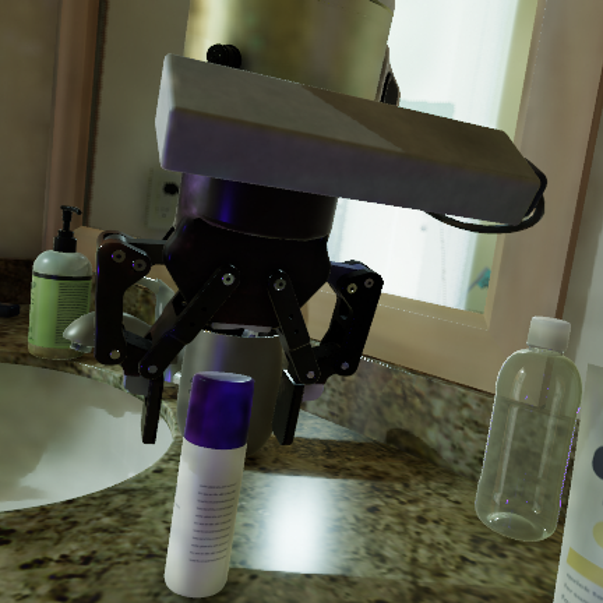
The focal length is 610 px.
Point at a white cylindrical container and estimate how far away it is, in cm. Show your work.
Pixel: (217, 500)
Opposite edges: (193, 597), (213, 449)
Span in the image = √((213 - 193)² + (597 - 449)²) = 149 px
Real span ≈ 8.2 cm
Distance = focal length · real span / span in the image = 610 · 8.2 / 149 = 33.6 cm
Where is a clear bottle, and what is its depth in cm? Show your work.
Pixel: (525, 415)
Opposite edges: (509, 537), (547, 349)
Span in the image = √((547 - 509)² + (537 - 349)²) = 192 px
Real span ≈ 13.7 cm
Distance = focal length · real span / span in the image = 610 · 13.7 / 192 = 43.5 cm
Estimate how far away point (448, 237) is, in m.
0.566
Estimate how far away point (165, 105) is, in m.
0.181
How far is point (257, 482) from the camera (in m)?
0.477
